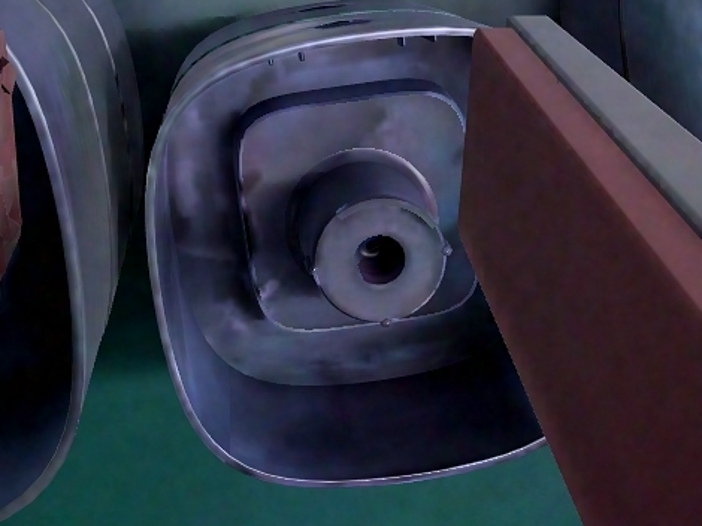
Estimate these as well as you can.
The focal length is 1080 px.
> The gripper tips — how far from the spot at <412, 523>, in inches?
9.0in
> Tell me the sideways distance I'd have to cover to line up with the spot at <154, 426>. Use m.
Left by 0.023m
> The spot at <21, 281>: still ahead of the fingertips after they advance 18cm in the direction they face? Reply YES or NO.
NO
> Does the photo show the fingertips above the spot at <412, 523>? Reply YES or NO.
YES
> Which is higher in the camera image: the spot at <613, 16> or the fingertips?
The spot at <613, 16>
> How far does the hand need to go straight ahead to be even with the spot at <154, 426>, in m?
0.150m
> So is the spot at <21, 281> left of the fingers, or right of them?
Left
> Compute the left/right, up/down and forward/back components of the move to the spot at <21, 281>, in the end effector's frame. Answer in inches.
Left by 1.5in, down by 2.2in and forward by 3.0in
